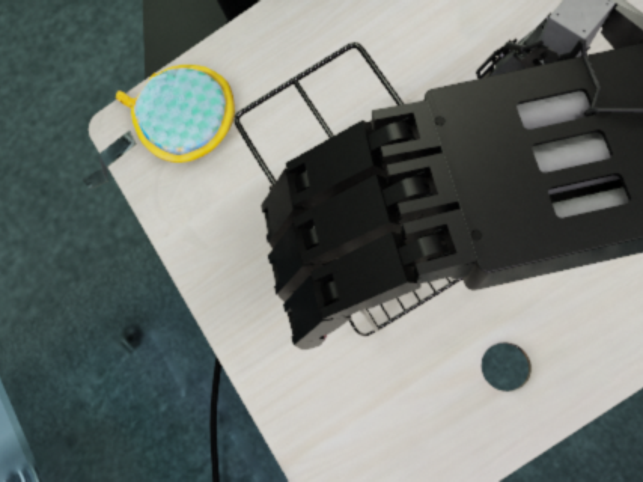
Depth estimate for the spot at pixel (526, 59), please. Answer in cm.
39.6 cm.
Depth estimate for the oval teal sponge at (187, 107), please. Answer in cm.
76.0 cm.
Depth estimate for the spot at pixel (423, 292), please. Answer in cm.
70.1 cm.
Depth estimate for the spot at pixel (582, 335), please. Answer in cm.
66.9 cm.
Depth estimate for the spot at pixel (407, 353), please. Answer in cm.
69.1 cm.
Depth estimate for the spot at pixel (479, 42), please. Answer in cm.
75.2 cm.
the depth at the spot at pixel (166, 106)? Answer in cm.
76.3 cm.
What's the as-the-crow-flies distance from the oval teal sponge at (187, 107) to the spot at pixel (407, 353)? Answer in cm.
37.2 cm.
